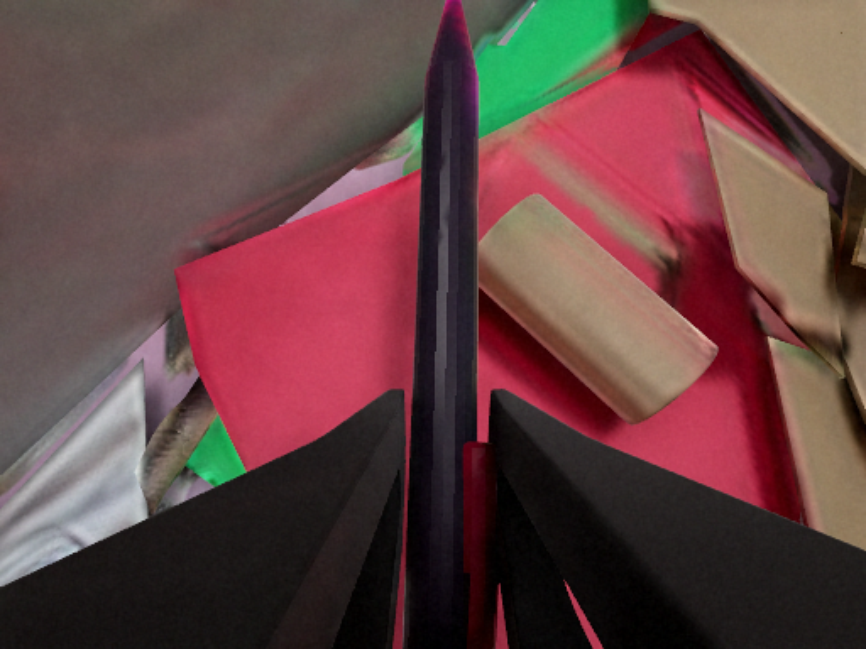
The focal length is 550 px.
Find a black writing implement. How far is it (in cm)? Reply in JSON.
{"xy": [452, 127], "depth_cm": 10.3}
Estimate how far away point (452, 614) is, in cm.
8.0
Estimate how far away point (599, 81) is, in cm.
21.9
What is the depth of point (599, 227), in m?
0.20
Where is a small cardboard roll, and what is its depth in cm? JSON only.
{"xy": [635, 327], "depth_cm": 14.9}
